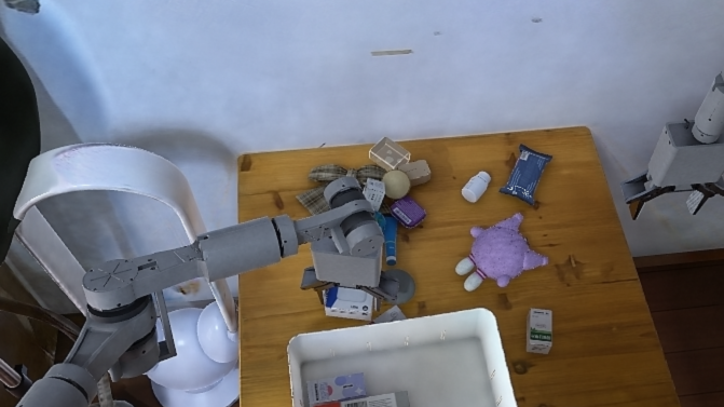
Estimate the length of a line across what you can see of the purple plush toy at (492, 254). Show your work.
Actual size: about 12.5 cm
Edge pixels: (457, 273), (523, 238)
Size in pixels = sqrt((523 - 457)^2 + (273 - 238)^2) = 75 px
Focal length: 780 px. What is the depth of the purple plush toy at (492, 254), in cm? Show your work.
Distance from the camera = focal length * actual size / size in pixels = 780 * 12.5 / 75 = 130.0 cm
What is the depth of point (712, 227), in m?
1.95
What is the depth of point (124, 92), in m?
1.27
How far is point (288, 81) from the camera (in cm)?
129.7
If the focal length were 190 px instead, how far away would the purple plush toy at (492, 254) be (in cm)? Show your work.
Distance from the camera = focal length * actual size / size in pixels = 190 * 12.5 / 75 = 31.7 cm
